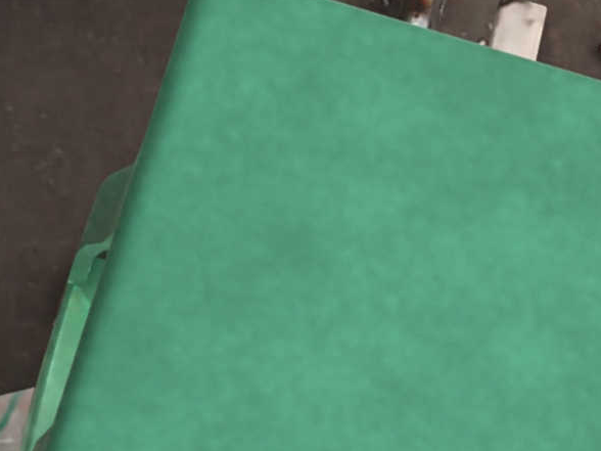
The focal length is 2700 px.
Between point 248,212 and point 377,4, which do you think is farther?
point 377,4

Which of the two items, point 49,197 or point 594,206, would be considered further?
point 49,197

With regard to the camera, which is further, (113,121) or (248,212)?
(113,121)

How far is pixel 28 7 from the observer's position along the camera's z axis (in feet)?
5.28

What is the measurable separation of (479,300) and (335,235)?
64 millimetres

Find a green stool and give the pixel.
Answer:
[507,397]

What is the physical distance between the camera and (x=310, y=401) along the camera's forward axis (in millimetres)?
1073

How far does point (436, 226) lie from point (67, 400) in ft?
0.56

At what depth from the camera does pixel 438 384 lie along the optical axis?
3.555ft

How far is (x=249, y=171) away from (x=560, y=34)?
1.897ft

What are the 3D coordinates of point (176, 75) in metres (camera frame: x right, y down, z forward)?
(-0.052, -0.062, 1.122)

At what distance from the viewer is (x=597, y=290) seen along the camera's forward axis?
1.11m

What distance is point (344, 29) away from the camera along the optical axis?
1.14 meters

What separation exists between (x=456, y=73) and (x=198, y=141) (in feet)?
0.38

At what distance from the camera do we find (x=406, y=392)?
1.08m

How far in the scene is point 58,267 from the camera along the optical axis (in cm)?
155.8

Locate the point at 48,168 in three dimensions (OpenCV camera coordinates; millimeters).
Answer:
(-147, -33, 1577)

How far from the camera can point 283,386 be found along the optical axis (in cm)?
107.4
